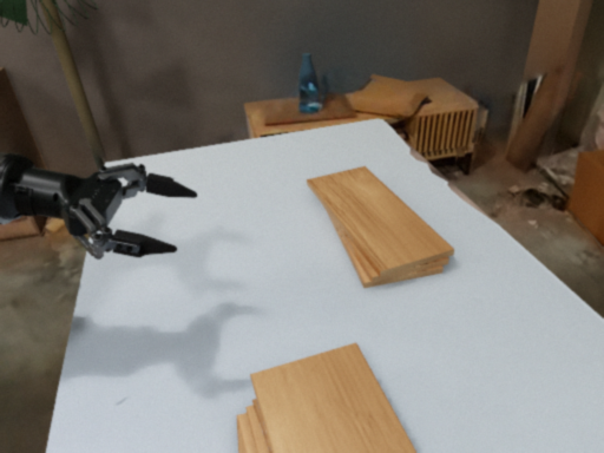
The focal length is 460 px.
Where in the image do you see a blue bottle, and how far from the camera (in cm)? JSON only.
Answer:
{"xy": [308, 99], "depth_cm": 234.4}

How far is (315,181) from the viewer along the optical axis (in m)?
0.895

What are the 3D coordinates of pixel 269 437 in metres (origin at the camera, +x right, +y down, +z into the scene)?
(-0.031, 0.202, 0.445)

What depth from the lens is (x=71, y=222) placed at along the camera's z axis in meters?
0.458

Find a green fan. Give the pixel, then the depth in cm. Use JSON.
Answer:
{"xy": [67, 65], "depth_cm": 196.9}

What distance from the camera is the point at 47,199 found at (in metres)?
0.471

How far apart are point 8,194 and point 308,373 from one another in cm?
35.8

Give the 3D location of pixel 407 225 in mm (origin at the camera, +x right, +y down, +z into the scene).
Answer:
(172, -1, 756)

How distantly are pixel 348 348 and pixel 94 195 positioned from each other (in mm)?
324

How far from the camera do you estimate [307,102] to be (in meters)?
2.351

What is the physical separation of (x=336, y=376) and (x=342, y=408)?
0.038m

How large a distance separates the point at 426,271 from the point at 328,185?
268 millimetres

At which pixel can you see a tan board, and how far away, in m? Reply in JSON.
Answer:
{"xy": [373, 277], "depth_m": 0.676}

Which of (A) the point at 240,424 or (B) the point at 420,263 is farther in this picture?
(B) the point at 420,263

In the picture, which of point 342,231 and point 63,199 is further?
point 342,231

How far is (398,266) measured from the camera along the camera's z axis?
2.215ft

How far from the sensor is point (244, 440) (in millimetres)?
480

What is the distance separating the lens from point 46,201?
0.471m

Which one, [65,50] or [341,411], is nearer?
[341,411]

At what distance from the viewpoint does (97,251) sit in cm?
44.3
